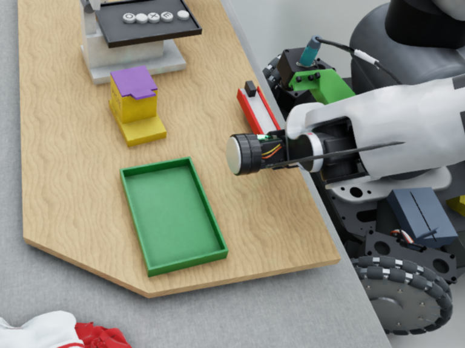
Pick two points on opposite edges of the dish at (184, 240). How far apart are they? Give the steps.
Physical span: about 8.6 cm
Edges: (133, 224), (209, 203)
Span in pixels = sqrt((209 - 133)^2 + (224 - 203)^2) = 79 px
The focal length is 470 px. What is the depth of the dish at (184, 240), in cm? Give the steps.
Depth = focal length * physical span / span in pixels = 470 * 8.6 / 79 = 51.2 cm
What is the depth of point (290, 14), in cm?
151.9
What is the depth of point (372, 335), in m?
0.521
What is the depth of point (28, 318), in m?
0.460
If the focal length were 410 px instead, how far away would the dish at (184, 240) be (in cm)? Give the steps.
Depth = focal length * physical span / span in pixels = 410 * 8.6 / 79 = 44.6 cm
